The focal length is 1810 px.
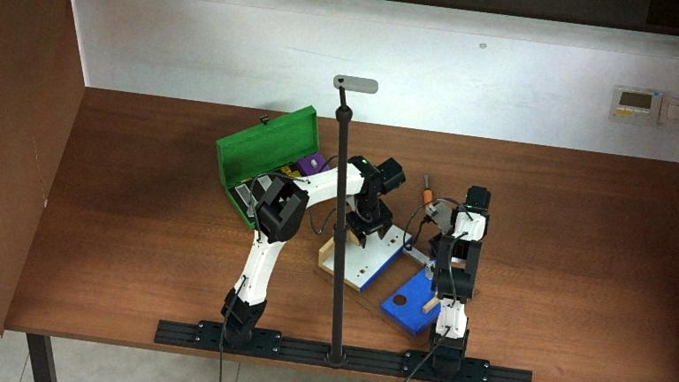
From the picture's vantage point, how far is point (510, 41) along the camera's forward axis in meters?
4.468

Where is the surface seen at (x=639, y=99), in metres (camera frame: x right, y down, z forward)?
(0.751, -0.229, 4.528)

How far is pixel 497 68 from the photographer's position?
14.913 ft

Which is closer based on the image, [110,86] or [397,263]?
[397,263]

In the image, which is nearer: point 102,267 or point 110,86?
point 102,267

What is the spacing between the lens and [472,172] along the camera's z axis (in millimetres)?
4656

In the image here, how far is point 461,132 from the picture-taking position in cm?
473.8

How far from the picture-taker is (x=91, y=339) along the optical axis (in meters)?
4.293

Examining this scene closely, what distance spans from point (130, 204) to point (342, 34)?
68.3 centimetres

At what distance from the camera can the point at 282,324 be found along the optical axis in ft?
14.178

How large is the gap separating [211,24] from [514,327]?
1083 mm

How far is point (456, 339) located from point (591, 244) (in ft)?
1.909

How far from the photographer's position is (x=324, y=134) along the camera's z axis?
472.9 cm

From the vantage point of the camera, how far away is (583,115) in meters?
4.624

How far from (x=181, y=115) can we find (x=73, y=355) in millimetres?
853

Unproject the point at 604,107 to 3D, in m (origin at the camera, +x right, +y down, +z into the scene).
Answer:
(0.672, -0.212, 4.592)

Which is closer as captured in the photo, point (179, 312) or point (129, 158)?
point (179, 312)
